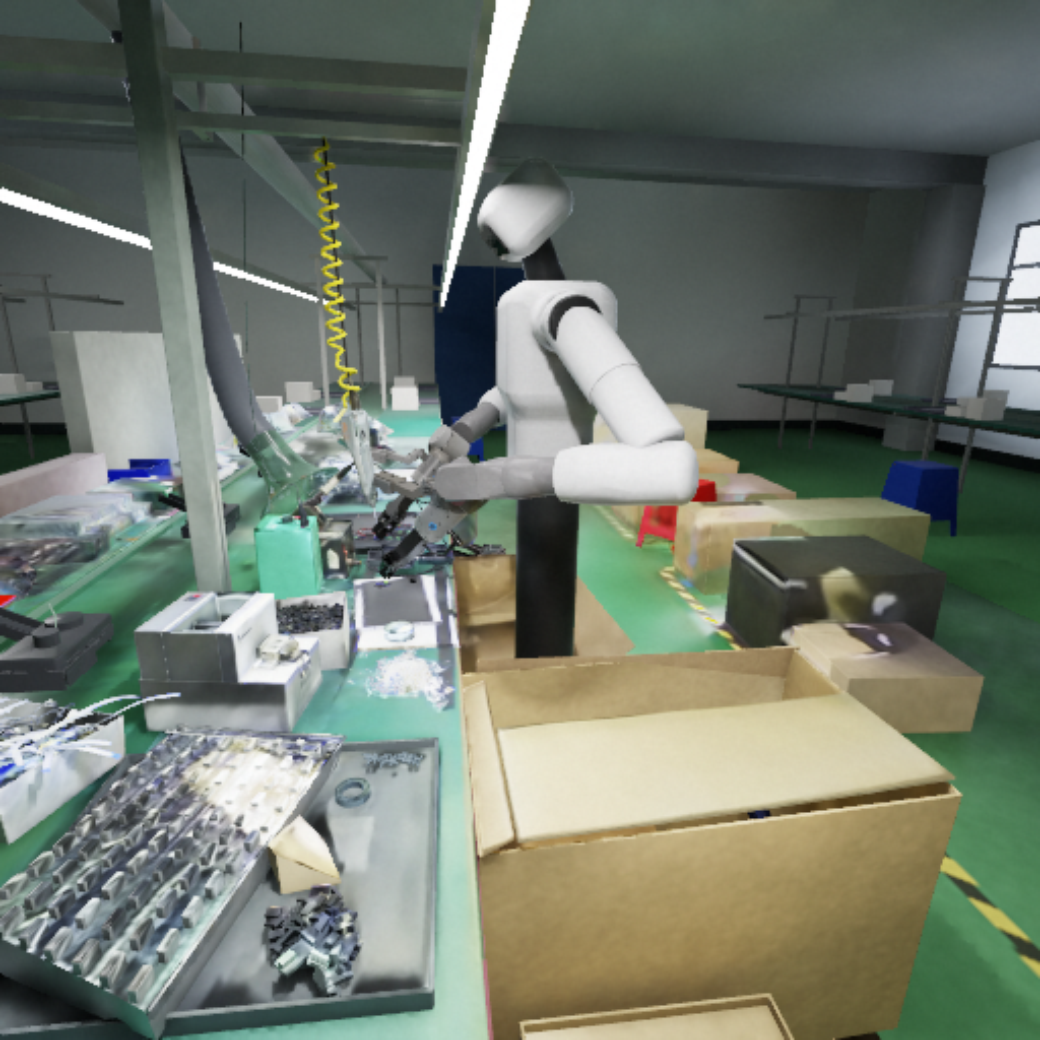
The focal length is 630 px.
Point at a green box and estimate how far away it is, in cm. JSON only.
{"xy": [299, 539], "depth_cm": 120.4}
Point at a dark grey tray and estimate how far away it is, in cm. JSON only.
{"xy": [374, 839], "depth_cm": 63.8}
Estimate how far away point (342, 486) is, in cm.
199.6
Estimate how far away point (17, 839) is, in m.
0.641
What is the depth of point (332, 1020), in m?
0.476
